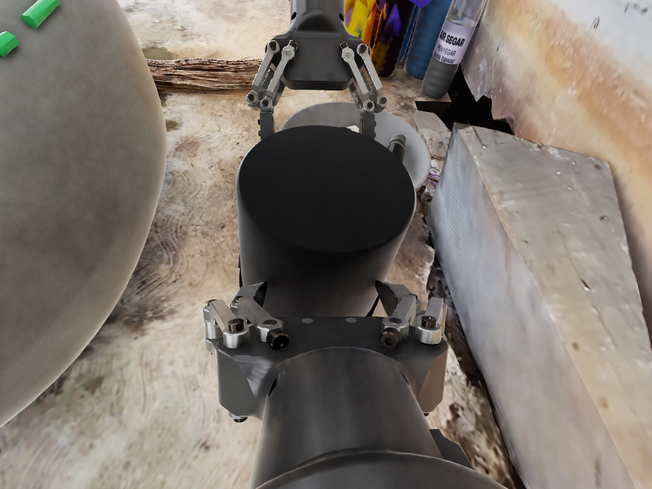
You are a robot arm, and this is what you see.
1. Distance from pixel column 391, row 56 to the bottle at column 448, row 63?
123 mm
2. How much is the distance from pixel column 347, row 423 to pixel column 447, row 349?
70 mm
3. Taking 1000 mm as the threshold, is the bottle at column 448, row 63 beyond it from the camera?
no
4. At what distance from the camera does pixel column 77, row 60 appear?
219 mm
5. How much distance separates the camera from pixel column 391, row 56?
662 mm
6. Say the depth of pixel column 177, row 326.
335 mm
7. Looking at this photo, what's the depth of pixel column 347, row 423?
64 mm
